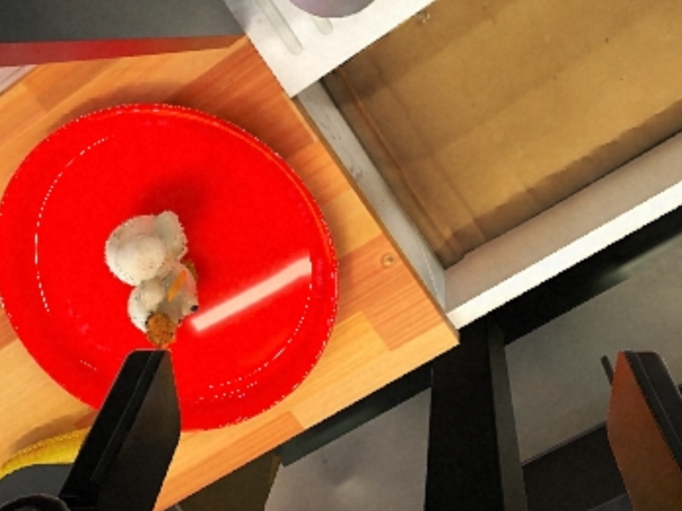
> Along the viewing direction, how far away is the white plush animal at (x=155, y=259)? (in cm) No need to be exact. Format: JSON
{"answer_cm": 34}
> Along the viewing direction, how far away is the spot at (x=24, y=147)? (in cm) No need to be exact. Format: JSON
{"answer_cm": 39}
> Along the viewing direction, how far away is the spot at (x=406, y=470)? (in cm) No need to be exact. Format: JSON
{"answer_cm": 111}
> Along the viewing direction, how far away is the spot at (x=624, y=214)? (in cm) No need to be exact. Format: JSON
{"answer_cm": 37}
